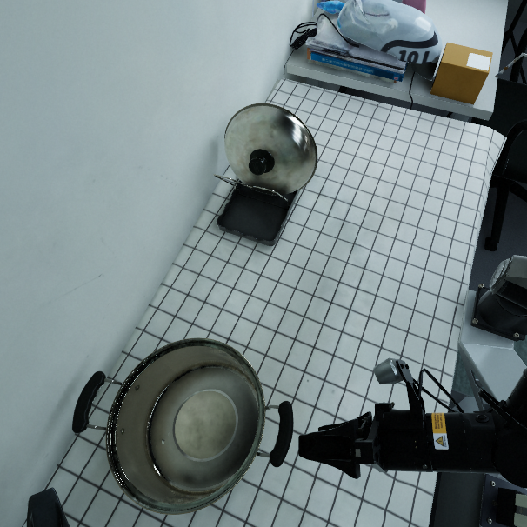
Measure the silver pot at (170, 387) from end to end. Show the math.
Actual size ≈ 22.5 cm
Edges: (147, 356), (225, 494)
Apparent size = √((225 - 147)² + (494 - 356)²) = 159 px
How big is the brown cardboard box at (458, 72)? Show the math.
Actual size ≈ 12.4 cm
Edges: (438, 67), (485, 79)
Apparent size = √((485 - 438)² + (79 - 67)²) = 49 px
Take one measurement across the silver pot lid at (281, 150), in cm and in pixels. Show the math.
Actual size ≈ 20.4 cm
Edges: (224, 134), (317, 160)
Apparent size = √((317 - 224)² + (160 - 134)²) = 97 px
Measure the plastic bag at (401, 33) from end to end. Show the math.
Actual size ≈ 28.8 cm
Edges: (345, 4), (440, 54)
Apparent size = √((440 - 345)² + (54 - 4)²) = 107 px
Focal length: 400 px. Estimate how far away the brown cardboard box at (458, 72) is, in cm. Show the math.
Distance = focal length × actual size / apparent size = 400 × 12.4 / 49 = 101.2 cm
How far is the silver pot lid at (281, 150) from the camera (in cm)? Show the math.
Distance = focal length × actual size / apparent size = 400 × 20.4 / 97 = 84.1 cm
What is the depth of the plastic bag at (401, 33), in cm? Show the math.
Distance = focal length × actual size / apparent size = 400 × 28.8 / 107 = 107.7 cm
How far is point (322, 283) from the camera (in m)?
0.81
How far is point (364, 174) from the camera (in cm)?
96.4
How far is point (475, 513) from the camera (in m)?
0.83
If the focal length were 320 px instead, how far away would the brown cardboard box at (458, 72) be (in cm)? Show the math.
Distance = focal length × actual size / apparent size = 320 × 12.4 / 49 = 81.0 cm
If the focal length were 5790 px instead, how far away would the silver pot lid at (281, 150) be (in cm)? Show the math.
Distance = focal length × actual size / apparent size = 5790 × 20.4 / 97 = 1217.7 cm
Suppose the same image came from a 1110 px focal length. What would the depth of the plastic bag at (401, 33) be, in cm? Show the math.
Distance = focal length × actual size / apparent size = 1110 × 28.8 / 107 = 298.8 cm
